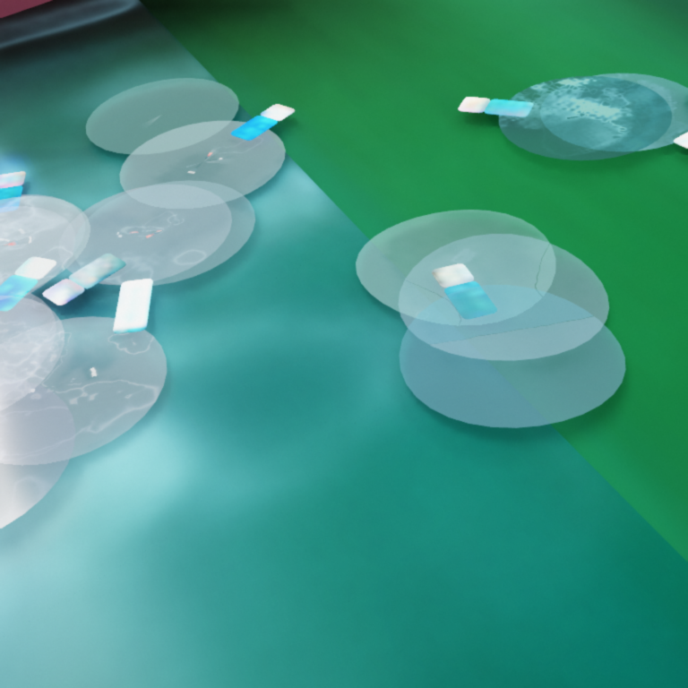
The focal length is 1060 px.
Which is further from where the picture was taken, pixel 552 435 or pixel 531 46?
pixel 531 46

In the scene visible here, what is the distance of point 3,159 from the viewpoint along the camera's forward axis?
29.5 centimetres

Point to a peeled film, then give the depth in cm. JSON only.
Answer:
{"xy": [258, 150], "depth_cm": 27.9}

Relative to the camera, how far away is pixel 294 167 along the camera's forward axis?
275mm

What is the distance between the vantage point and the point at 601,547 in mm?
173

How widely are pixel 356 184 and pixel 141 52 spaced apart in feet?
0.367

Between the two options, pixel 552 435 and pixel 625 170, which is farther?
pixel 625 170

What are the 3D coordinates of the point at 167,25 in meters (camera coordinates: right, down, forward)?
(-0.060, -0.108, 0.357)

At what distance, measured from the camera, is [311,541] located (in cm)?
18.0

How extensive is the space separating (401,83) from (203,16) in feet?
0.297

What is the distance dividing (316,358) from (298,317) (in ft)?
0.048

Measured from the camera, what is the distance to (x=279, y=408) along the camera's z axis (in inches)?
8.12

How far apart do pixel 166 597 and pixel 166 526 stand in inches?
0.61

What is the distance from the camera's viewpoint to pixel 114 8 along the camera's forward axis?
36.9cm

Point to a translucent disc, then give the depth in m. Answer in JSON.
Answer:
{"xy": [511, 386], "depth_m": 0.201}

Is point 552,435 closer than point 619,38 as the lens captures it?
Yes

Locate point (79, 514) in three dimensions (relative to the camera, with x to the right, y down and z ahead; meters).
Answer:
(-0.048, 0.031, 0.191)

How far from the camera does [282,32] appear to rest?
343 mm

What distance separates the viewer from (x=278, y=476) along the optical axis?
193mm
